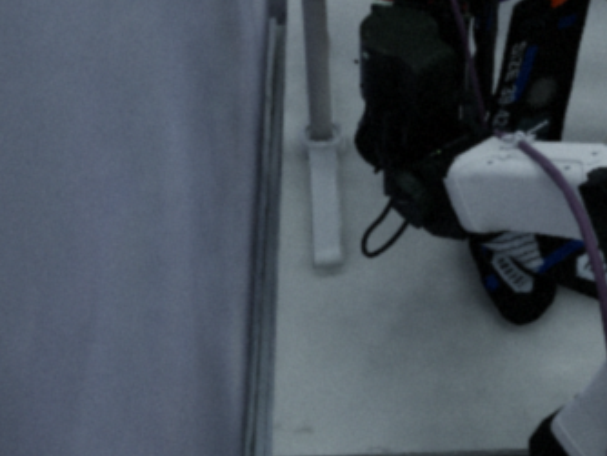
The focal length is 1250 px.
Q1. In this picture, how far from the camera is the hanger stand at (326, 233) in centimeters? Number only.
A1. 125.4

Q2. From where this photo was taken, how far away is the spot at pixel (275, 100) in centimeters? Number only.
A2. 149.7

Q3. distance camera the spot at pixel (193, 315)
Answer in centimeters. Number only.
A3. 90.7

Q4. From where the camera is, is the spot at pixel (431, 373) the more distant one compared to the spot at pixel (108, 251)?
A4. yes

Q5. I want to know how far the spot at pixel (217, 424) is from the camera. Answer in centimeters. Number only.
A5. 98.8

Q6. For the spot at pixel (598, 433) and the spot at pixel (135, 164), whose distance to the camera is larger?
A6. spot at pixel (598, 433)

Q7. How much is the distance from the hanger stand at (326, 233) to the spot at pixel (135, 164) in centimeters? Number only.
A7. 53.0

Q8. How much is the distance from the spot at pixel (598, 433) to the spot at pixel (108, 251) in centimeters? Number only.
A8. 38.7

